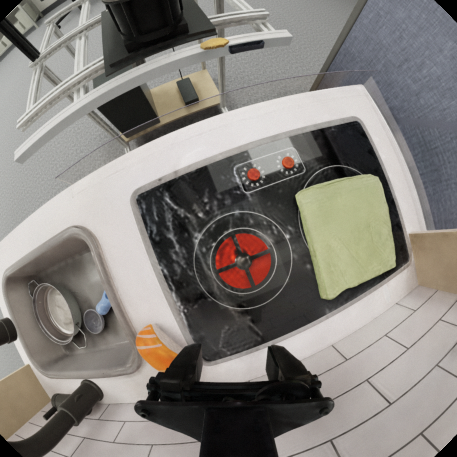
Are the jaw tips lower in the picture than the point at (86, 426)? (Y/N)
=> N.
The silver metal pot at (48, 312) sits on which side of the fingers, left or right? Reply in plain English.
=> To grasp the silver metal pot, the jaws have to slide left.
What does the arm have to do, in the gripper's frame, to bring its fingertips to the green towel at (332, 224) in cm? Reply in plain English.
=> In the tool frame, the green towel is offset from the fingertips by 9.4 centimetres right, 10.1 centimetres up and 4.2 centimetres forward.
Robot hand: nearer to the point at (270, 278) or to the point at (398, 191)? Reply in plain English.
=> The jaws are nearer to one of the point at (270, 278) and the point at (398, 191), namely the point at (270, 278).
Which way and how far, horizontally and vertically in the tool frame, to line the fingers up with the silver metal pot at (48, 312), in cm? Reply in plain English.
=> Aligning the claw with the silver metal pot at (48, 312) in the end effector's frame takes 31.3 centimetres left and 4.5 centimetres down.
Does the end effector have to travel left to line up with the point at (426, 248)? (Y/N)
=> N
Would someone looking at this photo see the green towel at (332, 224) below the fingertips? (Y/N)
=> N.
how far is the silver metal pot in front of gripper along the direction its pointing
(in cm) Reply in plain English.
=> The axial distance from the jaws to the silver metal pot is 11.5 centimetres.
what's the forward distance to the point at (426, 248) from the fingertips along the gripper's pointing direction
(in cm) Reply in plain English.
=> The gripper's remaining advance to be level with the point at (426, 248) is 2.7 centimetres.
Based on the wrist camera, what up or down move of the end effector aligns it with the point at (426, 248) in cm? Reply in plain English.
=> Seen from the wrist camera, the point at (426, 248) sits off the gripper axis vertically, at 7.3 centimetres up.
